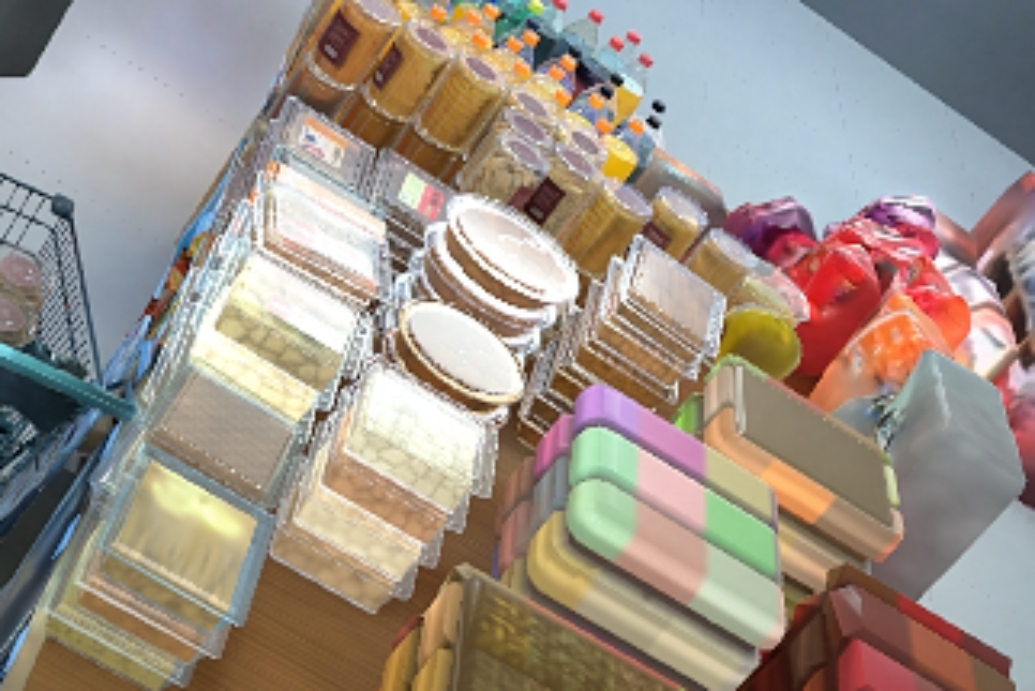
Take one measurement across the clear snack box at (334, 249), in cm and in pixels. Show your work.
True span ≈ 22.8 cm
Edge pixels: (254, 203), (388, 280)
Span in the image = √((388 - 254)² + (280 - 203)²) = 155 px
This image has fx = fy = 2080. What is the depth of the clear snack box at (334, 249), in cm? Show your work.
Distance = focal length · true span / span in the image = 2080 · 22.8 / 155 = 306.0 cm
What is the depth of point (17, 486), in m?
3.55
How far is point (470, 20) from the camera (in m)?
4.07
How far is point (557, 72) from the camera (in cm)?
411.2
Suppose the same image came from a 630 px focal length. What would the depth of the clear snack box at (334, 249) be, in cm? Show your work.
Distance = focal length · true span / span in the image = 630 · 22.8 / 155 = 92.7 cm
